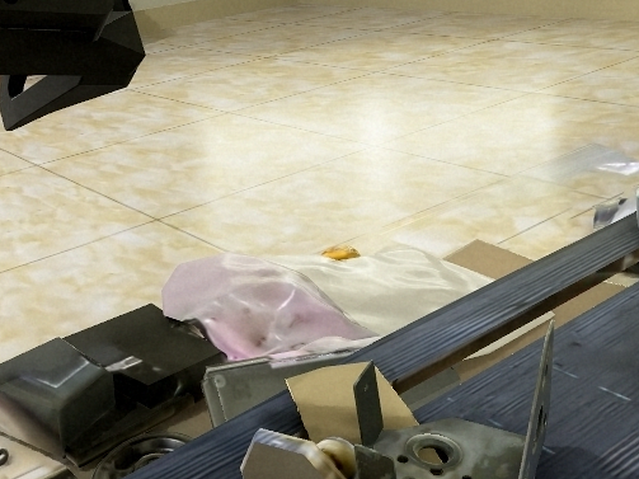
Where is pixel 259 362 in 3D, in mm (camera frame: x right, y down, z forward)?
(-53, 108, 702)

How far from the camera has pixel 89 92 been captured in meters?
0.266

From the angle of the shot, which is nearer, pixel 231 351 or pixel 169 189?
pixel 231 351

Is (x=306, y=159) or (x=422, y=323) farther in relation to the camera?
(x=306, y=159)

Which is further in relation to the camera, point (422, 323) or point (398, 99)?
point (398, 99)

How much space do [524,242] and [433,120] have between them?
2.139 feet

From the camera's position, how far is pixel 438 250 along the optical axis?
43.40 inches

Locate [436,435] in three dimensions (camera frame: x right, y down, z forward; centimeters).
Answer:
(4.3, 7.4, 30.7)

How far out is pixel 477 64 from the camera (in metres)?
2.191

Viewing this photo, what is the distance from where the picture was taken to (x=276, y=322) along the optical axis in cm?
83.2

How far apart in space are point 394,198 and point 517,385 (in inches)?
37.81

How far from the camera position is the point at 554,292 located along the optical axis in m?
0.422

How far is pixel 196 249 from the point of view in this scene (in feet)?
3.801

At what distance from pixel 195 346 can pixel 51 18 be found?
610 mm

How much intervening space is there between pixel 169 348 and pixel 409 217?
1.705 feet

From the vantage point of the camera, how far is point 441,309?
1.353 ft

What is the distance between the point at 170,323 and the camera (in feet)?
2.824
